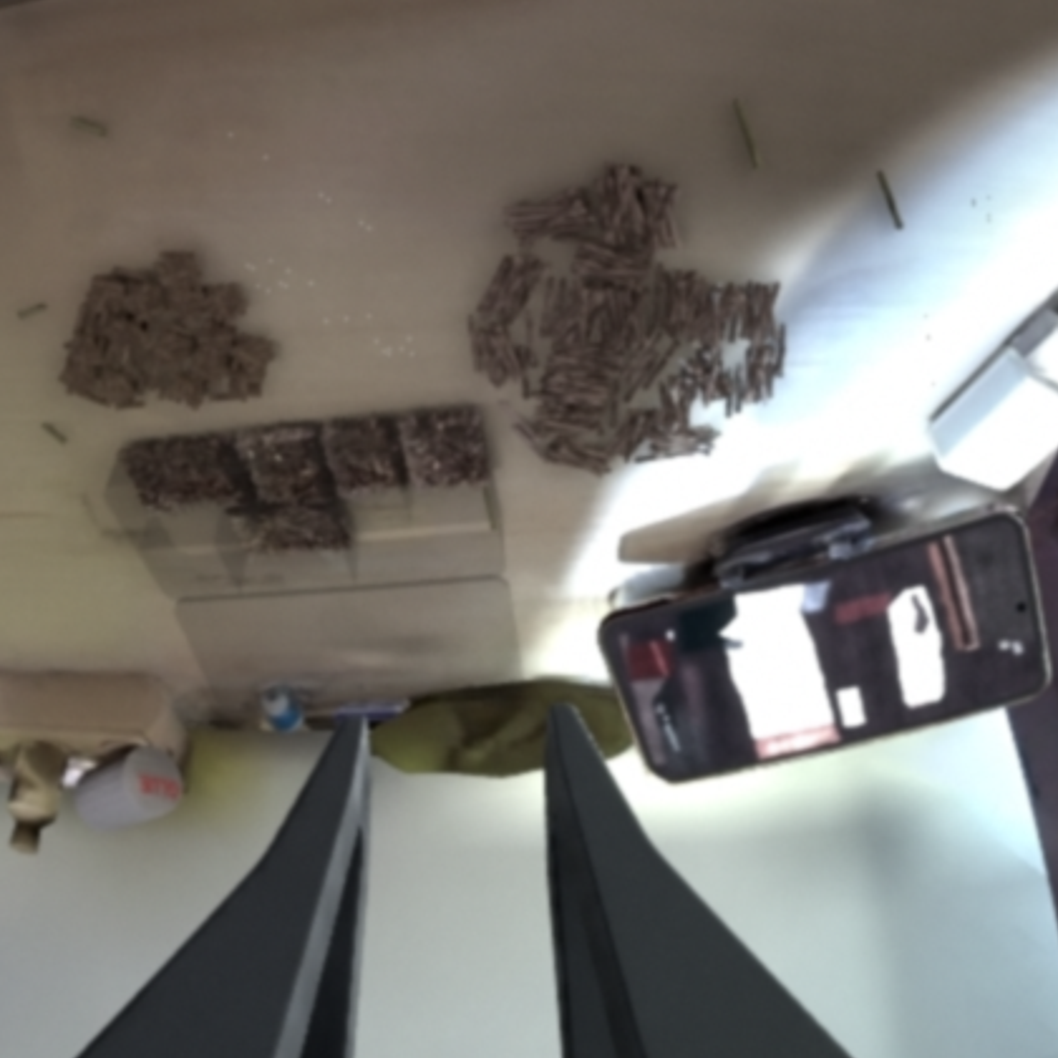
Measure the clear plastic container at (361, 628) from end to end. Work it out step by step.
Real size ≈ 12.2 cm
Edges: (161, 590), (503, 550)
Apparent size = √((503 - 161)² + (590 - 550)²) = 344 px
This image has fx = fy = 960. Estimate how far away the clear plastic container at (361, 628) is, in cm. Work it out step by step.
Depth = focal length · real size / apparent size = 960 · 12.2 / 344 = 34.0 cm
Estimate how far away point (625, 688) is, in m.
0.340
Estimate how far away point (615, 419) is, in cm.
28.8
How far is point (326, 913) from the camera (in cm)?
9.4
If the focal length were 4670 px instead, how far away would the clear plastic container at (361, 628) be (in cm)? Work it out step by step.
Depth = focal length · real size / apparent size = 4670 · 12.2 / 344 = 165.6 cm
